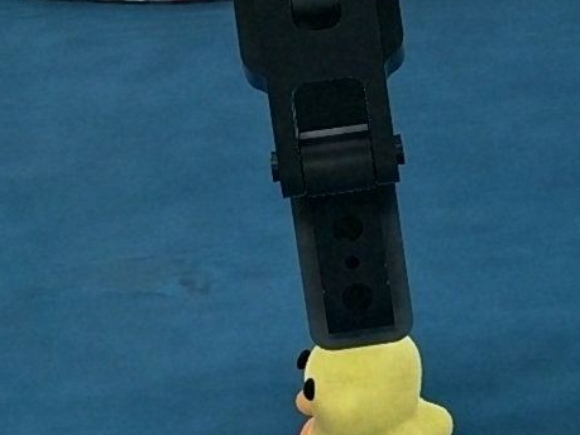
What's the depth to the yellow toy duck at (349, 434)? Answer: Approx. 1.2 meters
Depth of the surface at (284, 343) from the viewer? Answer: Approx. 1.3 meters
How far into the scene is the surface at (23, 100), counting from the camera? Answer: Approx. 1.4 meters
